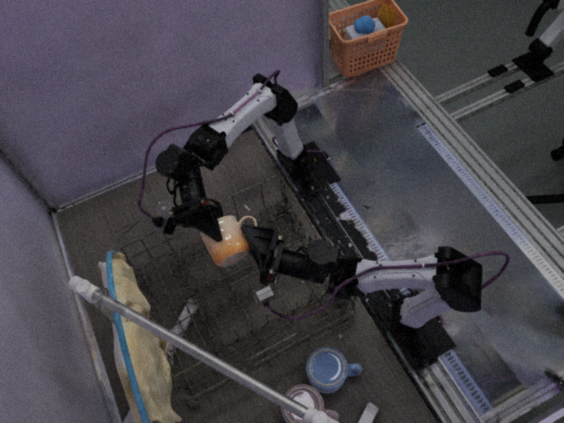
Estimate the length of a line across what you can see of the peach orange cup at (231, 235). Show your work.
True size ≈ 11.1 cm
Edge pixels: (222, 216), (243, 258)
Size in pixels = √((243 - 222)² + (258 - 216)²) = 47 px
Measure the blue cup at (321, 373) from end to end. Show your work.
True size ≈ 10.5 cm
Edge pixels: (309, 382), (344, 357)
Size in pixels = √((344 - 309)² + (382 - 357)²) = 43 px
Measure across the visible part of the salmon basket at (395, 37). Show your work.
True size ≈ 28.0 cm
Edge pixels: (331, 47), (408, 22)
Size in pixels = √((408 - 331)² + (47 - 22)²) = 81 px
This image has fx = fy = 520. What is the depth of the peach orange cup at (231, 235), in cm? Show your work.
Distance from the camera = focal length · true size / size in pixels = 520 · 11.1 / 47 = 122.8 cm
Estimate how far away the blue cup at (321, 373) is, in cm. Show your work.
Distance from the camera = focal length · true size / size in pixels = 520 · 10.5 / 43 = 127.0 cm
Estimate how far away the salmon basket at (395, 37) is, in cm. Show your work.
Distance from the camera = focal length · true size / size in pixels = 520 · 28.0 / 81 = 179.8 cm
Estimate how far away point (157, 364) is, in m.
1.095
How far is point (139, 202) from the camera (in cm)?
125.3
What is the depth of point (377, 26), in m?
1.798
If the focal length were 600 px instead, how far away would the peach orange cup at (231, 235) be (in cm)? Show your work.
Distance from the camera = focal length · true size / size in pixels = 600 · 11.1 / 47 = 141.7 cm
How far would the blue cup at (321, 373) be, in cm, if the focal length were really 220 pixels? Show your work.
Distance from the camera = focal length · true size / size in pixels = 220 · 10.5 / 43 = 53.7 cm
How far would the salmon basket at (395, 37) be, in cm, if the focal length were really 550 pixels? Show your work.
Distance from the camera = focal length · true size / size in pixels = 550 · 28.0 / 81 = 190.1 cm
